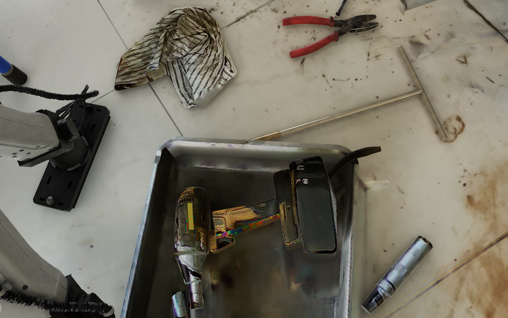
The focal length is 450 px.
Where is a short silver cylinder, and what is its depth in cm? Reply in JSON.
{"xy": [180, 312], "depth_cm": 67.3}
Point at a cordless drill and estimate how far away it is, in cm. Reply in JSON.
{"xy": [302, 182], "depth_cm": 66.5}
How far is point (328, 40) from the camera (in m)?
0.83
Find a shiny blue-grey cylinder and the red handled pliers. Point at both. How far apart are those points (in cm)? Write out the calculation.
Shiny blue-grey cylinder: at (381, 290), depth ≈ 65.4 cm
Red handled pliers: at (352, 28), depth ≈ 83.3 cm
Difference across the image ≈ 43.8 cm
Depth difference = 83.3 - 65.4 = 17.9 cm
Total distance = √(difference across the image² + depth difference²) = √(43.8² + 17.9²) = 47.3 cm
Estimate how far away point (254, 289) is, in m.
0.69
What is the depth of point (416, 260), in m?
0.66
